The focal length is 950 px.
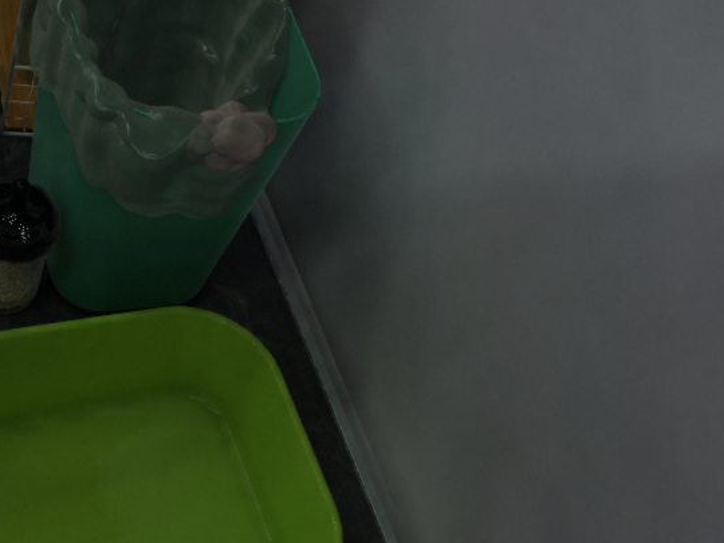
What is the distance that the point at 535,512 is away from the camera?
723mm

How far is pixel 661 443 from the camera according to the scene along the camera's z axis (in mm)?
611

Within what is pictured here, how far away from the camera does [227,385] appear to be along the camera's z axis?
83.6 cm

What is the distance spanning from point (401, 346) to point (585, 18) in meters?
0.343

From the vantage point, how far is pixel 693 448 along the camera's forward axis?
1.933 ft

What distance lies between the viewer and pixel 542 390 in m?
0.704

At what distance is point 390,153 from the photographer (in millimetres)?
843

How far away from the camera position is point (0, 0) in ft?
3.321

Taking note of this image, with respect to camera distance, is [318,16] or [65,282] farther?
[318,16]

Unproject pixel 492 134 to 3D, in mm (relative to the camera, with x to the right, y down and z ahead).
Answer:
(99, -103, 725)

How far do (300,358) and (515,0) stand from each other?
39.9 centimetres

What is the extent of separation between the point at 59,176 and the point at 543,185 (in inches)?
14.97

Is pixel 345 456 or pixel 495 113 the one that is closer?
pixel 495 113

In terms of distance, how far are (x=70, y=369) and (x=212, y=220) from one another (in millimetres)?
166

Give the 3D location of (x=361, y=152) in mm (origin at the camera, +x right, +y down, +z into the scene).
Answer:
(0, -109, 883)

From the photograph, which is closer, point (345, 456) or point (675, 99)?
point (675, 99)

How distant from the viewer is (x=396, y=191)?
0.841 metres

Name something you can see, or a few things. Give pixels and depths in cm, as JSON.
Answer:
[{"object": "translucent trash bag", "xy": [220, 148], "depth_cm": 66.9}]
